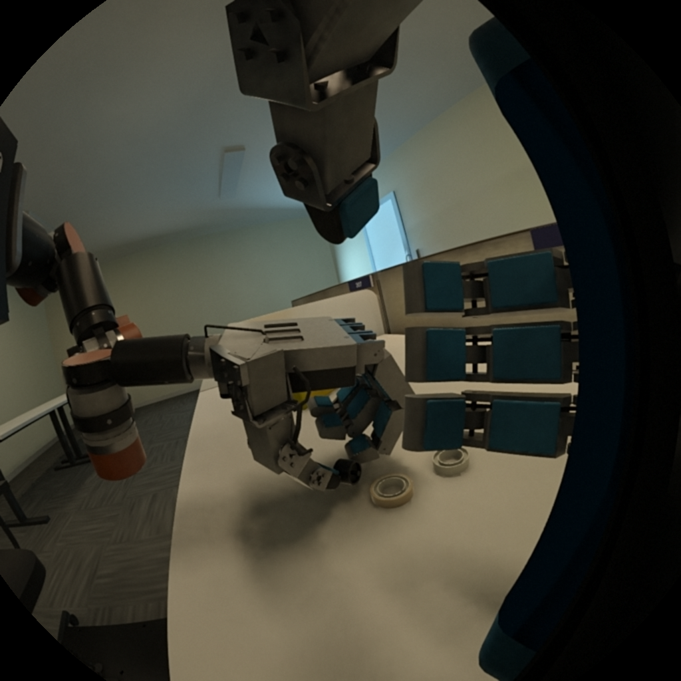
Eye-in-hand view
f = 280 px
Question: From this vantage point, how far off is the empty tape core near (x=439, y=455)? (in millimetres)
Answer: about 269 millimetres

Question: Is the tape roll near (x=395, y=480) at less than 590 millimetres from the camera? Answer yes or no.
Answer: yes

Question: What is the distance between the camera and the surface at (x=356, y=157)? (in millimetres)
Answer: about 82 millimetres

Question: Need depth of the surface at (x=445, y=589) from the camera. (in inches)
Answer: about 4.9 inches

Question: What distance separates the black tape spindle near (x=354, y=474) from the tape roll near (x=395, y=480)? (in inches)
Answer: about 1.7 inches

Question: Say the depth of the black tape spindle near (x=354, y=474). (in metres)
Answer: about 0.251 metres

